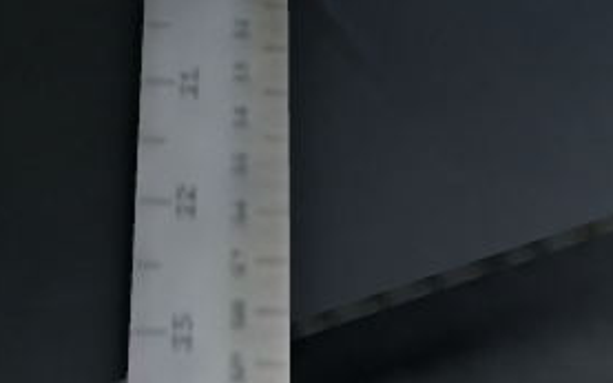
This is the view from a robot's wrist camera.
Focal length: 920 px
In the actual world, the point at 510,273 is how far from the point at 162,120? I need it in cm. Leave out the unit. 48.7
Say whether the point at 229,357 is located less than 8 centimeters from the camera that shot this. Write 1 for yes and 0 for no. 0
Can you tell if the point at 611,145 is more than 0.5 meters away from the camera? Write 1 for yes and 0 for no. 0
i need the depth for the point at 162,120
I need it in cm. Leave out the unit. 18.1
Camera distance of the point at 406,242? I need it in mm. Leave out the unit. 184
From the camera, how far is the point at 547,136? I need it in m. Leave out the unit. 0.196
